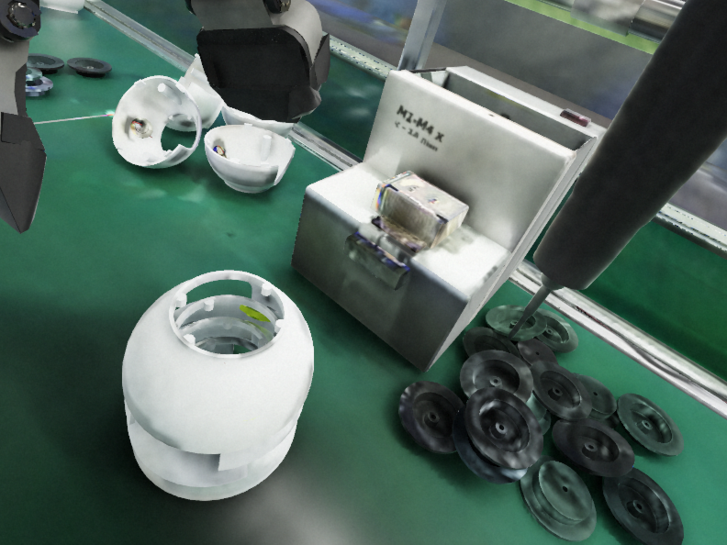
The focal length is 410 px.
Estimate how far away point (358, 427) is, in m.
0.220
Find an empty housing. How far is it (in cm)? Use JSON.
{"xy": [142, 149], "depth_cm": 36.1}
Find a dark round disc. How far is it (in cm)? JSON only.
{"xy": [521, 439], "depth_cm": 21.4}
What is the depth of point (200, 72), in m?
0.416
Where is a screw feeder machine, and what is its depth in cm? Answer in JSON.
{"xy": [413, 260], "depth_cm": 22.8}
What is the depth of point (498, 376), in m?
0.254
